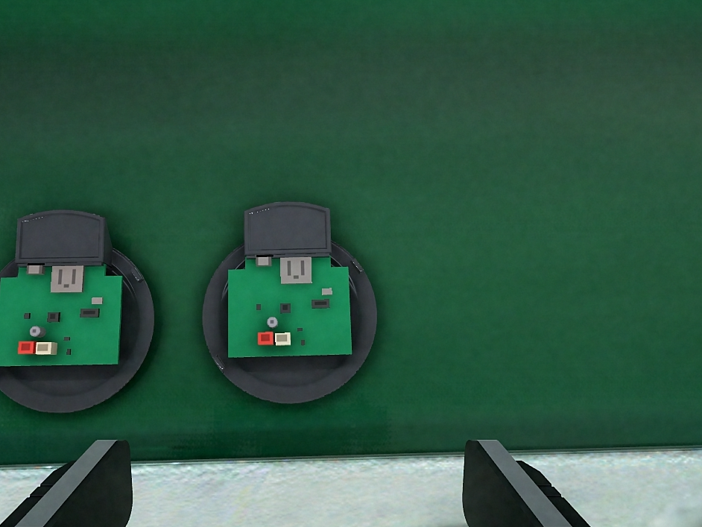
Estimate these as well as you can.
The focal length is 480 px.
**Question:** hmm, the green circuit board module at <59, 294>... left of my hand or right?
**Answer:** left

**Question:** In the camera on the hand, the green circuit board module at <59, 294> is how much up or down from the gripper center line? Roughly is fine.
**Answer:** up: 3 cm

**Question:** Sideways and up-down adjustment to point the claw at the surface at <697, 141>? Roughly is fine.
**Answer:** right: 22 cm, up: 11 cm

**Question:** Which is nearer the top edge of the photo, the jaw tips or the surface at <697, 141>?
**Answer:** the surface at <697, 141>

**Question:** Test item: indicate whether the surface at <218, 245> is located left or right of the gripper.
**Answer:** left

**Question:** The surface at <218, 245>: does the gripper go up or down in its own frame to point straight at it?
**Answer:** up

